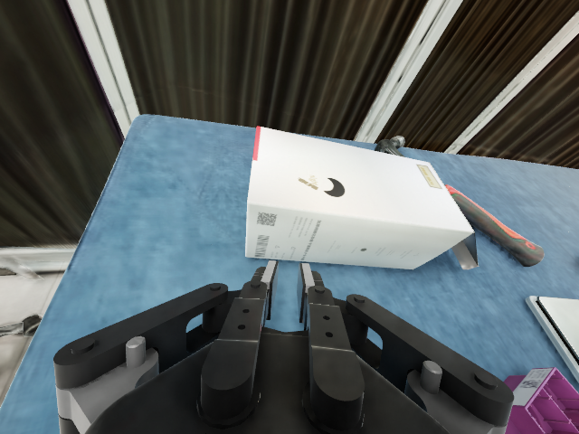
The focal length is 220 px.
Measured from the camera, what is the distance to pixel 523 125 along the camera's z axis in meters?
0.670

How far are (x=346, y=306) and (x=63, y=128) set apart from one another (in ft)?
1.794

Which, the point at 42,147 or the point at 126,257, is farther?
the point at 42,147

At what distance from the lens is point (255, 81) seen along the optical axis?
0.391 meters

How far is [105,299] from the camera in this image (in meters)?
0.168

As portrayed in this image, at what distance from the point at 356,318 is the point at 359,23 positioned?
448 millimetres

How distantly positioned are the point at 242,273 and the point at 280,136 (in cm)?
13.7

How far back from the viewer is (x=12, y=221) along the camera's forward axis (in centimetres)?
59.4

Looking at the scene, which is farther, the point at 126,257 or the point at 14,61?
the point at 14,61

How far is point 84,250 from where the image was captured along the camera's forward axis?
18.5 centimetres

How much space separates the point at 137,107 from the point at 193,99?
9.4 cm

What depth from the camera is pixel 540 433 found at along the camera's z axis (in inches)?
6.12

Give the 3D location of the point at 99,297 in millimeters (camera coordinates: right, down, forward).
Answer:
(-146, 61, 168)

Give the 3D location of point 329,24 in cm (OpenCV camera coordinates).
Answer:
(6.4, -30.4, 34.7)

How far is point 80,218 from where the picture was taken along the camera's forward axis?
592 millimetres

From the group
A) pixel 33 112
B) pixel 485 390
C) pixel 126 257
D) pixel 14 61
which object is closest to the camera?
pixel 485 390

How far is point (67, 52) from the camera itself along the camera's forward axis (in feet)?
0.982
